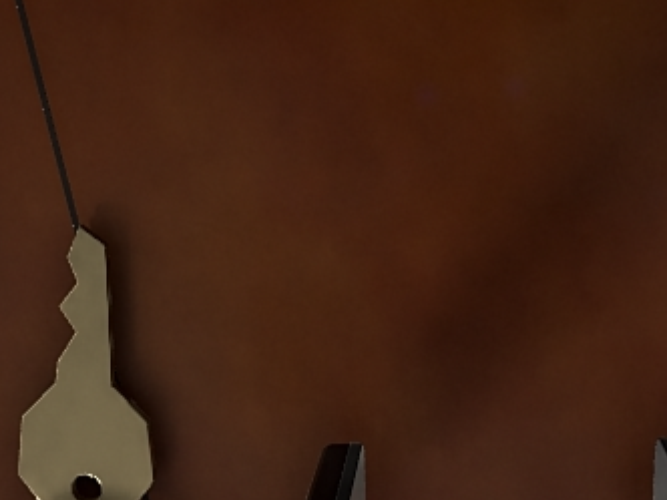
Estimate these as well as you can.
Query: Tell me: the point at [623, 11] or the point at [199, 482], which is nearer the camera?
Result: point at [623, 11]
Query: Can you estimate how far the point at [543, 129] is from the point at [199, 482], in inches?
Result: 3.2
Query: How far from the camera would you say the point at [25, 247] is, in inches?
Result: 6.8
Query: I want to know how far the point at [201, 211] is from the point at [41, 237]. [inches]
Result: 1.0
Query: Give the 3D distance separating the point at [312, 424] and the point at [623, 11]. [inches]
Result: 3.2
